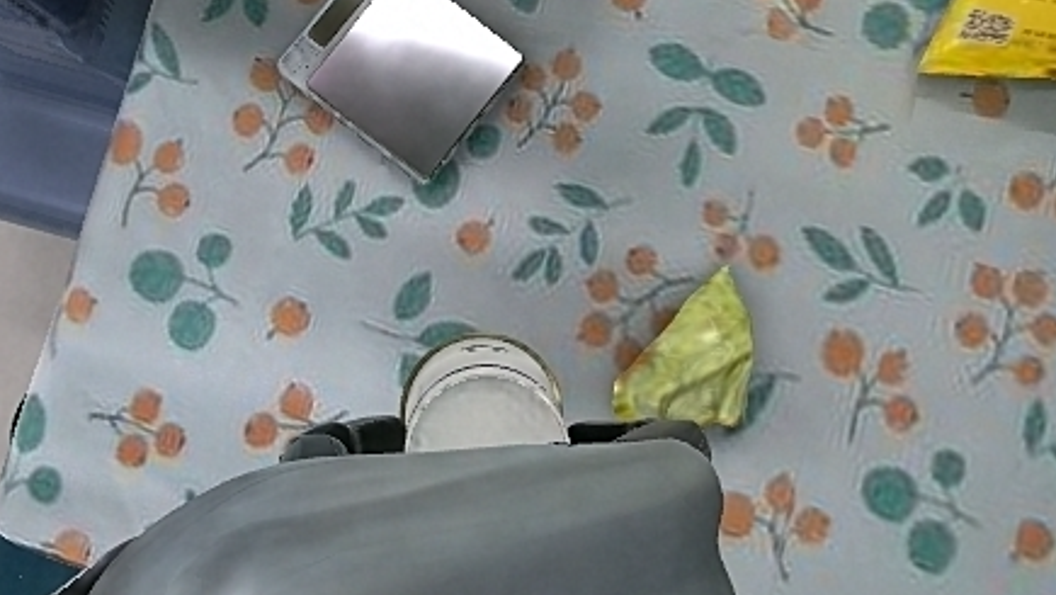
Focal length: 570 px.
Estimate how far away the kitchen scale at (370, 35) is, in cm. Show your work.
Real size ≈ 12.6 cm
Opposite edges: (325, 4), (477, 124)
Size in the image = √((477 − 325)² + (124 − 4)²) = 194 px
Depth = focal length × real size / size in the image = 570 × 12.6 / 194 = 37.0 cm
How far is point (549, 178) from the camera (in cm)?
36.4
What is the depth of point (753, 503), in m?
0.352
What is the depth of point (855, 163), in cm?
36.4
